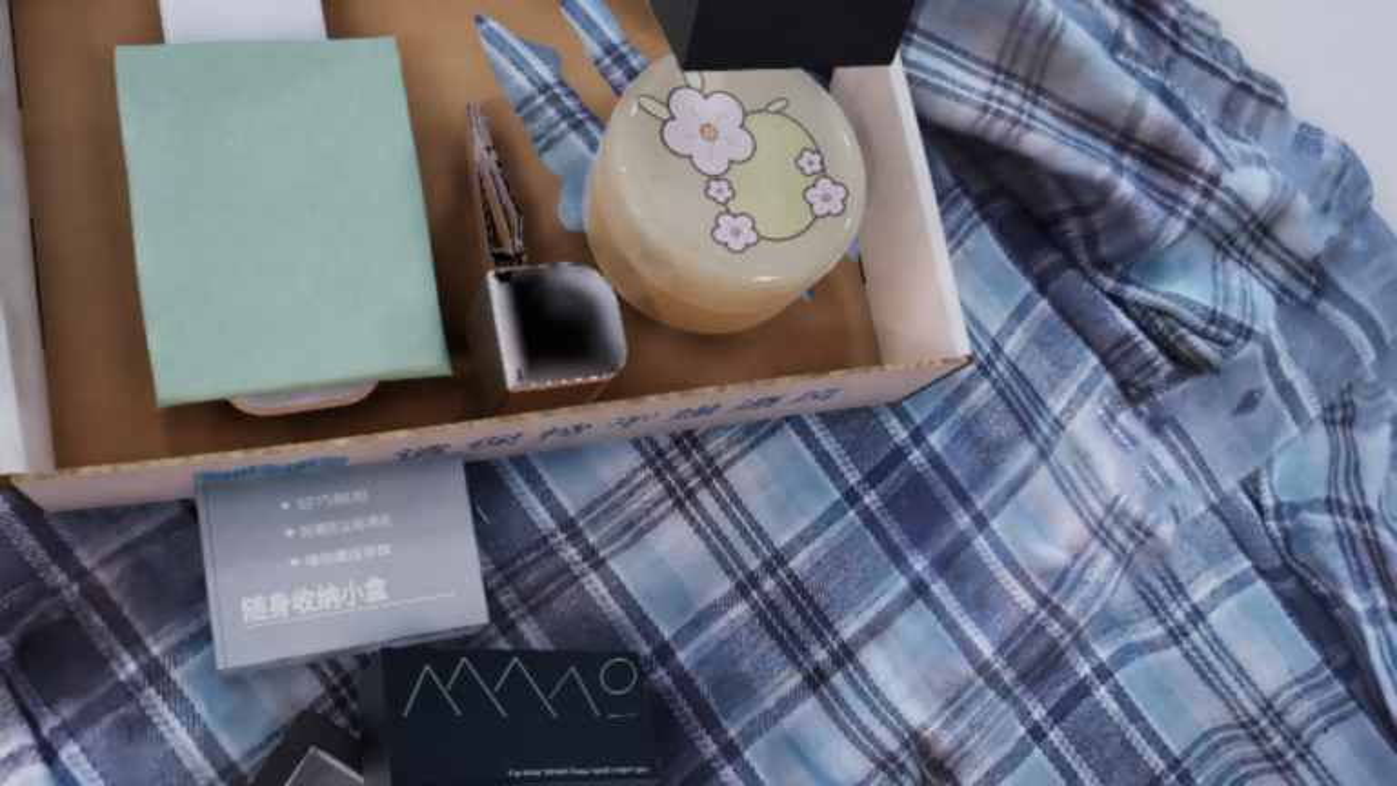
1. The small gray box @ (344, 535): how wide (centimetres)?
Around 6.5 centimetres across.
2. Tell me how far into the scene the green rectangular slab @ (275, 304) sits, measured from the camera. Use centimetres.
33.8 centimetres or so.
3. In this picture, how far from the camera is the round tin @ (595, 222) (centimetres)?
Estimated at 37.6 centimetres.
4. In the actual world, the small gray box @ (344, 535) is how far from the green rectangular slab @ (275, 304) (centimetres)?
About 6.1 centimetres apart.
